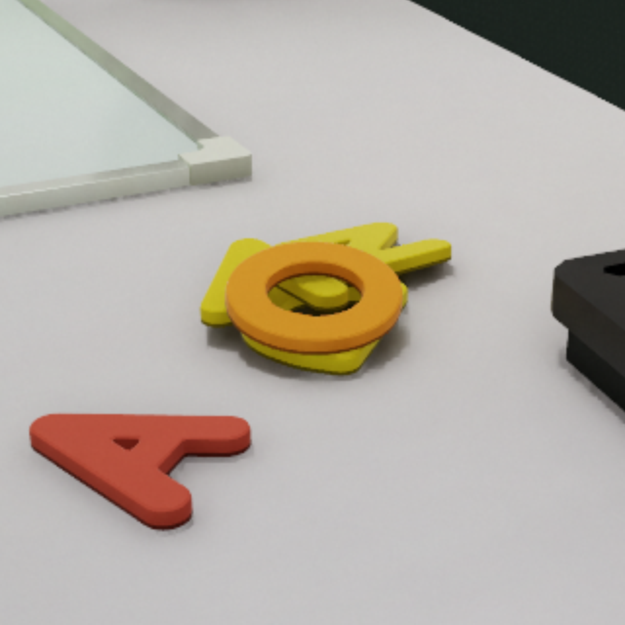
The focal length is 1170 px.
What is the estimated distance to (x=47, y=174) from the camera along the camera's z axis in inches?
14.64

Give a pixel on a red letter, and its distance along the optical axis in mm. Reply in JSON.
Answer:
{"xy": [129, 458], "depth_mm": 233}

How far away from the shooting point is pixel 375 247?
0.314m

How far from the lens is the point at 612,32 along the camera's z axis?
1.952 ft

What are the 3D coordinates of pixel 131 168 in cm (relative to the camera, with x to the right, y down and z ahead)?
(-5.6, -4.5, 37.1)

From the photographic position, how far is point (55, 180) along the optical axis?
362mm

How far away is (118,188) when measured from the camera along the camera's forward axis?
36.5 cm

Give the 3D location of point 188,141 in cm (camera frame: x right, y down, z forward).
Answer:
(-4.2, -5.8, 40.1)

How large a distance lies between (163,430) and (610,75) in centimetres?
42.3

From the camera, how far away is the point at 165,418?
24.6 centimetres

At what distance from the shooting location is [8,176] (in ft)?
1.215

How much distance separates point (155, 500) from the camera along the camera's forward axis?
221 mm
